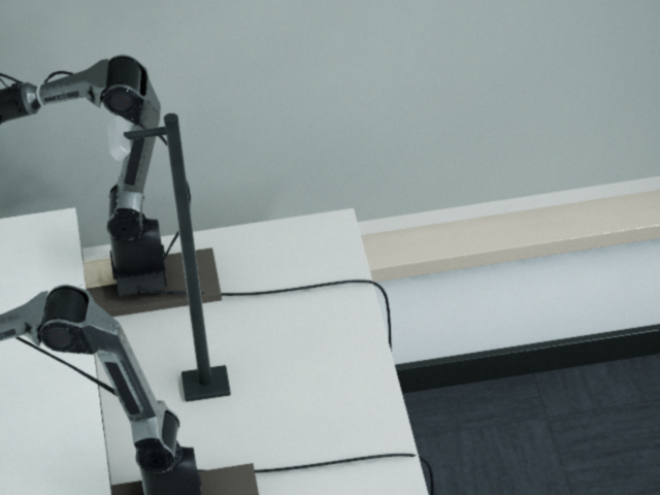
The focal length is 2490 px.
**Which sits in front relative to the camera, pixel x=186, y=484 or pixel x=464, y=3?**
Pixel x=186, y=484.

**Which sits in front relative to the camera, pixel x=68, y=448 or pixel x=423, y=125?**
Pixel x=68, y=448.

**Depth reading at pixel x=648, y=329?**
17.4 ft.

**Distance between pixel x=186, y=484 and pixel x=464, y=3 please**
4.2 ft.

